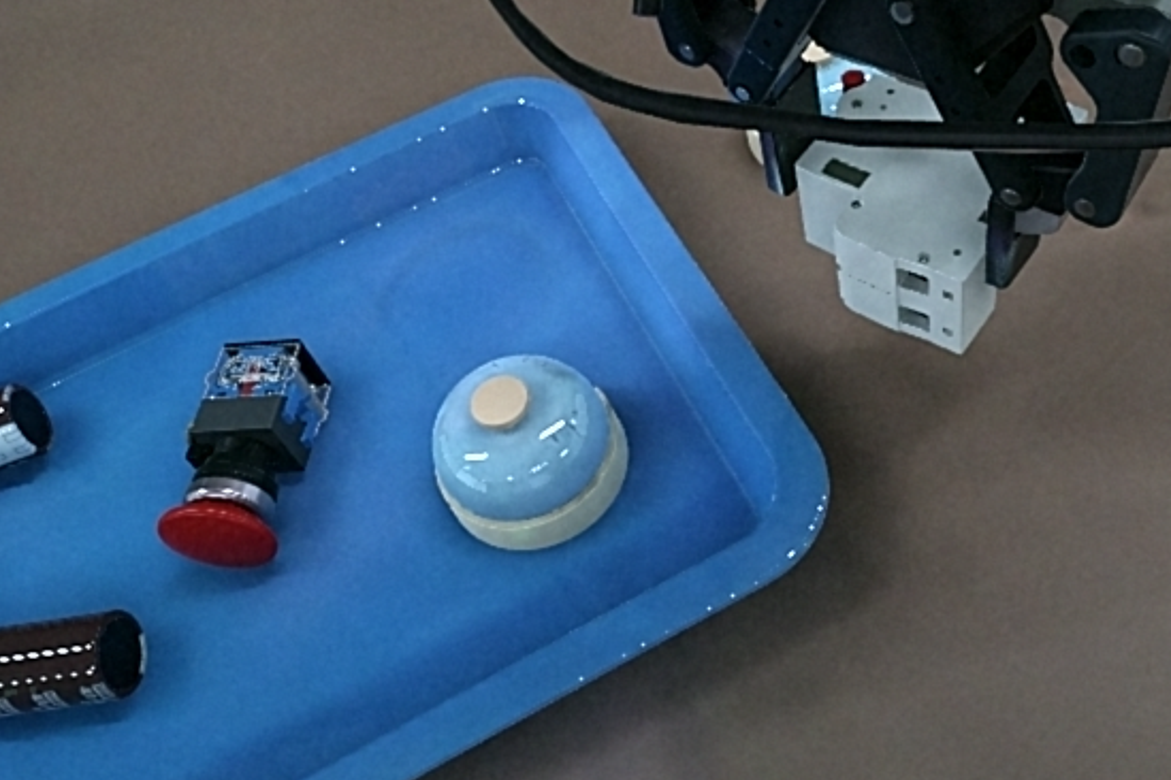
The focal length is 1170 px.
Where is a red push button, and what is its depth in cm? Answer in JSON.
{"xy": [284, 416], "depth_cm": 41.5}
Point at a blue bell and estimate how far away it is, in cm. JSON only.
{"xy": [538, 465], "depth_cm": 37.9}
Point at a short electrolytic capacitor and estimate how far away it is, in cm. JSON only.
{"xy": [9, 440], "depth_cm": 43.4}
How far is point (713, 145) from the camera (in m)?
0.504
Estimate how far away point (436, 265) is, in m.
0.482
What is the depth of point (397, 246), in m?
0.491
